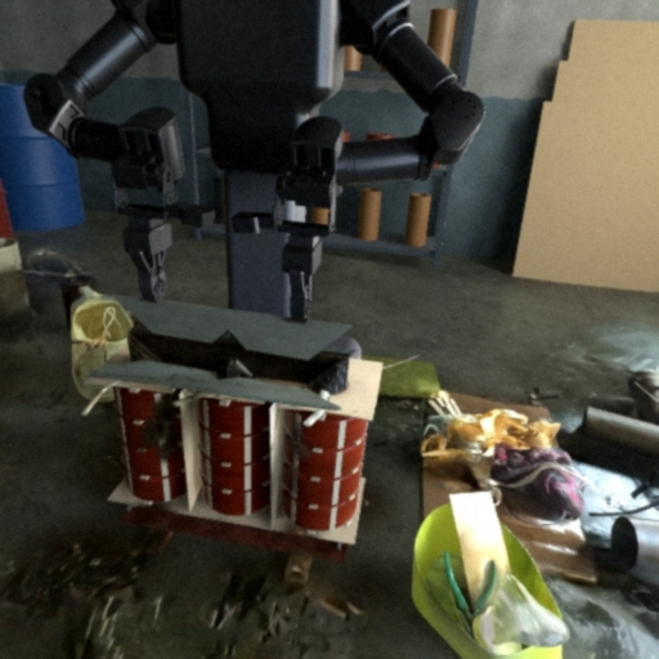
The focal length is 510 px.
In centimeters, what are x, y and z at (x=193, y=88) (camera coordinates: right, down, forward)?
(-28.4, -50.6, 106.4)

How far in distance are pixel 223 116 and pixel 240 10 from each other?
20.2 centimetres

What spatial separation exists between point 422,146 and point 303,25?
1.116 ft

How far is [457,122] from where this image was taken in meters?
0.871

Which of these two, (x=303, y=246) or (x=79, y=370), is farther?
(x=79, y=370)

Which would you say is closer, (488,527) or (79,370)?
(488,527)

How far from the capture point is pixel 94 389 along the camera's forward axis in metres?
1.695

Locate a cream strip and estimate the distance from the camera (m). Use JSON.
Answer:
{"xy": [471, 525], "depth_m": 1.149}

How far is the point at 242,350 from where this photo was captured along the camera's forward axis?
3.446 feet

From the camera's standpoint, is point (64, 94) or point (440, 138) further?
point (64, 94)

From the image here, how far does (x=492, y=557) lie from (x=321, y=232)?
2.644ft

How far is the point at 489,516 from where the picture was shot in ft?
3.827

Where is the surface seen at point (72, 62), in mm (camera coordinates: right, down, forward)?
(-515, -535, 1018)

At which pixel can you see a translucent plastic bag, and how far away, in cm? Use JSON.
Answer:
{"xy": [547, 631], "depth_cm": 90.0}

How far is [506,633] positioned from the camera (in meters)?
0.929

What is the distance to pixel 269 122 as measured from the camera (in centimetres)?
108.2

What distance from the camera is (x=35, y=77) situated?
0.977 meters

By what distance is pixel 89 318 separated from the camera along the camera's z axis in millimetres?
1853

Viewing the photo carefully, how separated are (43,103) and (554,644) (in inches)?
53.44
